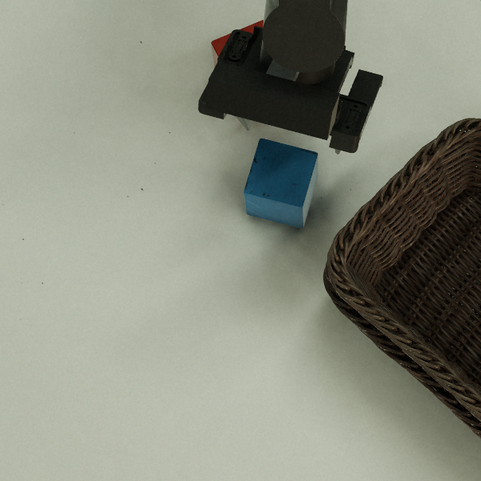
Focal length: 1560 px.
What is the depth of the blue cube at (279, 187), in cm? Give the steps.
True size: about 6.8 cm
Edge pixels: (271, 220), (290, 145)
Size in pixels = sqrt((290 - 271)^2 + (220 - 145)^2) = 77 px
Depth = focal length * true size / size in pixels = 1560 * 6.8 / 77 = 137.8 cm
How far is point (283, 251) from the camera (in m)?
1.319
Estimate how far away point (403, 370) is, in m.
1.299
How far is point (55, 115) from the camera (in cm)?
133.4
